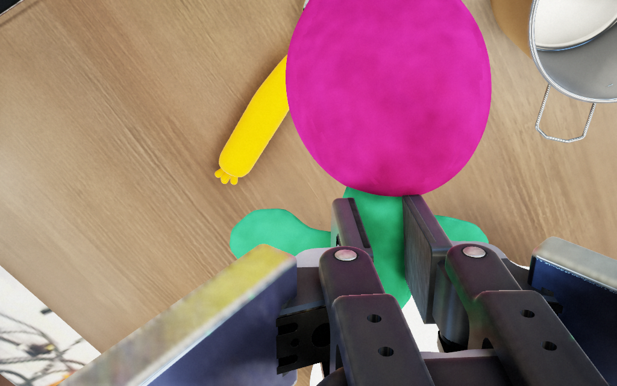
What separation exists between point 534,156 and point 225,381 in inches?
12.67

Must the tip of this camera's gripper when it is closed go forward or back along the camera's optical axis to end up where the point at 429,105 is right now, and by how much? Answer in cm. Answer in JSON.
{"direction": "back", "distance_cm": 2.2}

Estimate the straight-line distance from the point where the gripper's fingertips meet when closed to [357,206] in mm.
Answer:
10

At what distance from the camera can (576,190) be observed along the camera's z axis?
394mm

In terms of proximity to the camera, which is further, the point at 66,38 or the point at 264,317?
the point at 66,38

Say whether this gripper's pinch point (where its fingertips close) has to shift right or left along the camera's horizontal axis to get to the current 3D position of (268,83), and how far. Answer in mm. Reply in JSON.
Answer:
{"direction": "left", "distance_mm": 42}

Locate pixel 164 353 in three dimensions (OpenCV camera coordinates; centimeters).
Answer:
(-2.3, 2.5, 9.1)

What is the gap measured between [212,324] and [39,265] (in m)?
0.35

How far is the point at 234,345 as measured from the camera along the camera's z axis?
106 mm

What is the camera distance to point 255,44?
32.6 centimetres

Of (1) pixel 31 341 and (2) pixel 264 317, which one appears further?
(1) pixel 31 341

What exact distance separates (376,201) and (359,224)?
0.065 feet

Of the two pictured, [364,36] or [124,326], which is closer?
[364,36]

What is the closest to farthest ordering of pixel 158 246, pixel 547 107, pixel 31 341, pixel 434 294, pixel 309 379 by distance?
pixel 434 294 < pixel 547 107 < pixel 158 246 < pixel 309 379 < pixel 31 341

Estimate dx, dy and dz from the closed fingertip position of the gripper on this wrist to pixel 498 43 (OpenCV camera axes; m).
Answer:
(0.090, -0.096, 0.159)

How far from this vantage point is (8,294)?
131.5 centimetres

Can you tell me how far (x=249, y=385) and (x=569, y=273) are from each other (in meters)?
0.07

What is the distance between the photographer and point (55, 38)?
12.55 inches

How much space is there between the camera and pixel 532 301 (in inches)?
4.08

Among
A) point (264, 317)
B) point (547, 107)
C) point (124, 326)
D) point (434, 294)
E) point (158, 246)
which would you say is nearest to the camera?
point (264, 317)

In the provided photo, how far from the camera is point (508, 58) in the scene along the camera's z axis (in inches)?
13.32

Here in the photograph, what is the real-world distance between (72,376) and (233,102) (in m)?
0.27

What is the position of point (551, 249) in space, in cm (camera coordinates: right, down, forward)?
(5.2, 1.2, 12.4)

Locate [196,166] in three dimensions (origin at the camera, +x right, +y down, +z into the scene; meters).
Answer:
(-0.072, -0.017, 0.368)

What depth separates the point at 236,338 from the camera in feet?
0.35

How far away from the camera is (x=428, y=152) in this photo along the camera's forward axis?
0.16 m

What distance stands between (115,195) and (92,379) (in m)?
0.31
